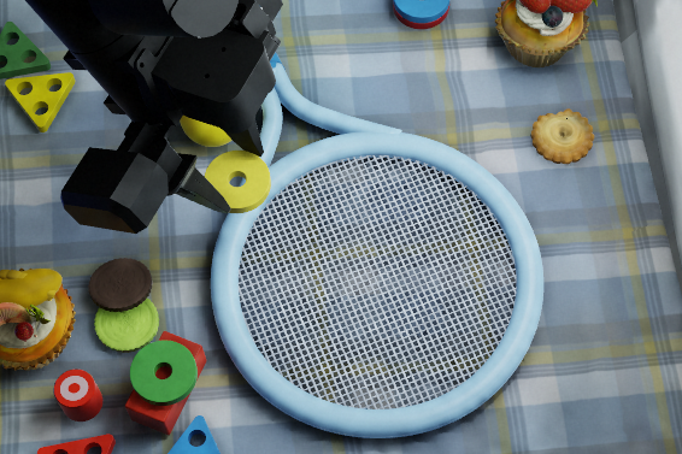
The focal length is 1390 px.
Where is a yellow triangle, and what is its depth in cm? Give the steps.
Location: (41, 98)
Opposite edges: (21, 109), (69, 72)
Apparent size = √((69 - 21)² + (109 - 72)²) = 61 px
True size ≈ 4.6 cm
Distance from the camera = focal length × true size / apparent size = 1390 × 4.6 / 61 = 104.8 cm
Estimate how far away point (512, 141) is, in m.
1.03
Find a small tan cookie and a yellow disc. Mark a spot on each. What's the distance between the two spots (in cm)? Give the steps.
Small tan cookie: pixel (556, 133), depth ≈ 102.2 cm
Yellow disc: pixel (254, 169), depth ≈ 92.0 cm
Gap in the image plane ≈ 21.5 cm
Depth gap = 102.2 - 92.0 = 10.2 cm
Total distance = √(gap in the image plane² + depth gap²) = √(21.5² + 10.2²) = 23.8 cm
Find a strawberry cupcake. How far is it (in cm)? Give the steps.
Location: (556, 11)
Opposite edges: (501, 1), (587, 31)
Apparent size = √((587 - 501)² + (31 - 1)²) = 91 px
True size ≈ 6.9 cm
Distance from the camera = focal length × true size / apparent size = 1390 × 6.9 / 91 = 105.4 cm
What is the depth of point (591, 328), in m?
0.97
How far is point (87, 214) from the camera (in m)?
0.83
